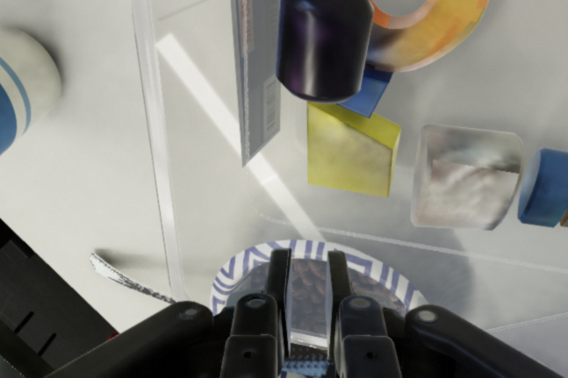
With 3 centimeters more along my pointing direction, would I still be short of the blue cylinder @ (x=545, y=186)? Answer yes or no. Yes
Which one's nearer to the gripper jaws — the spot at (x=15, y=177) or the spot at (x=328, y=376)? The closer one is the spot at (x=328, y=376).
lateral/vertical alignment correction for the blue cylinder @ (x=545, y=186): 11.4 centimeters right and 1.5 centimeters up should do it.
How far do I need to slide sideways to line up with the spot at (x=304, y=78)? 0.1 centimeters left or so.
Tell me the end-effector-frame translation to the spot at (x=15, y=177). The TCP reaches the spot at (x=15, y=177) after a tool-frame translation of 21.2 centimeters left, 1.8 centimeters down and 18.6 centimeters forward.
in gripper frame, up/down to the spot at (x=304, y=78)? Should be 6.8 centimeters up.
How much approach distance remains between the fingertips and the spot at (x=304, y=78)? 3.7 centimeters from the fingertips.
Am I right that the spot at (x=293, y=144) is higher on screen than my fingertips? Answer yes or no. Yes.
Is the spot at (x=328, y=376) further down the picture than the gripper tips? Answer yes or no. Yes.
